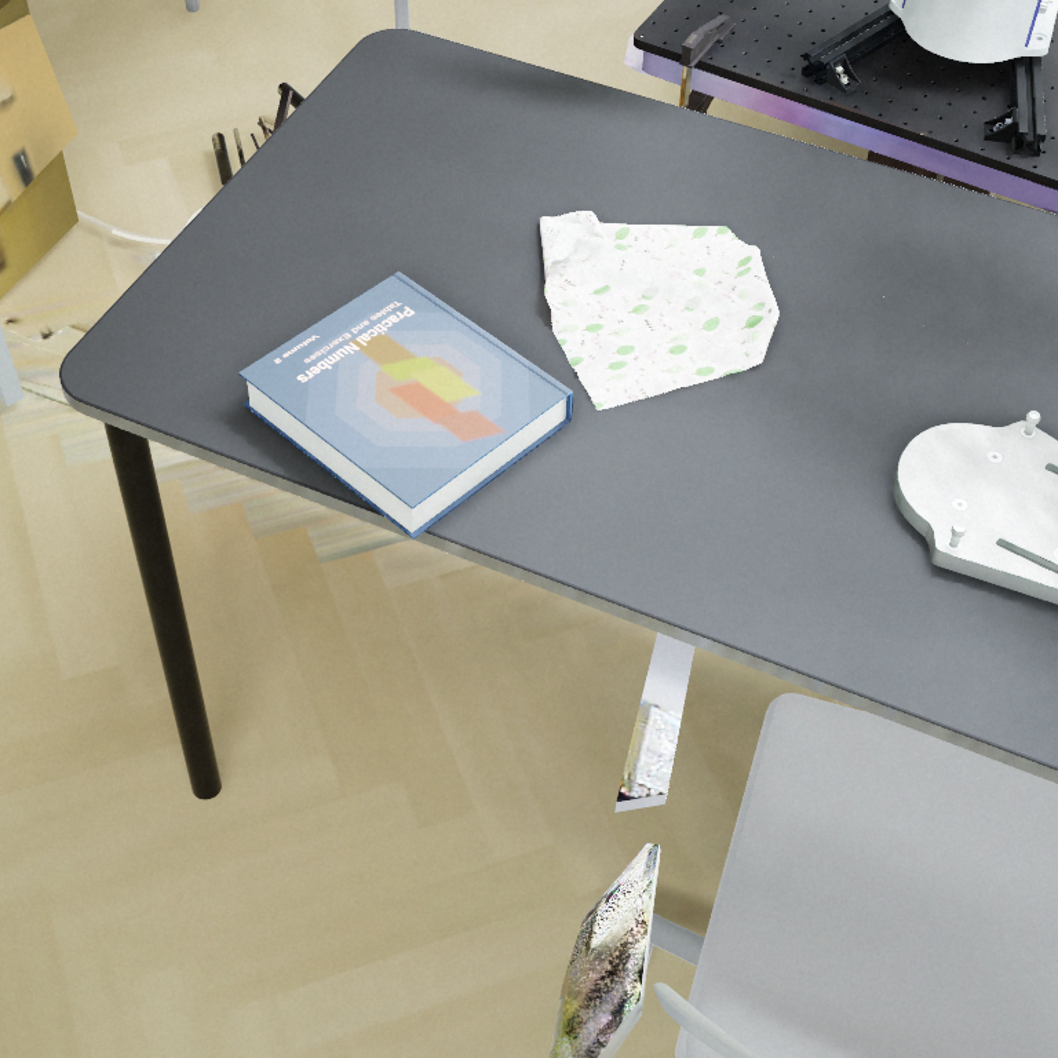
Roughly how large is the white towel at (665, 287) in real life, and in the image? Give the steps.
Actual size ≈ 23.2 cm
Edge pixels: (552, 318), (761, 261)
Apparent size = √((761 − 552)² + (318 − 261)²) = 217 px
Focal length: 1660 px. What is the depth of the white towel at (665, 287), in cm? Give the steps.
Depth = focal length × actual size ÷ apparent size = 1660 × 23.2 ÷ 217 = 177.5 cm
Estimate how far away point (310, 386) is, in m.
1.540
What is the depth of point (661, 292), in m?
1.682
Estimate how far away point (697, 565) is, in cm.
146.5
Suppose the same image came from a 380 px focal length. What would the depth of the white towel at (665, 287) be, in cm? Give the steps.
Depth = focal length × actual size ÷ apparent size = 380 × 23.2 ÷ 217 = 40.6 cm
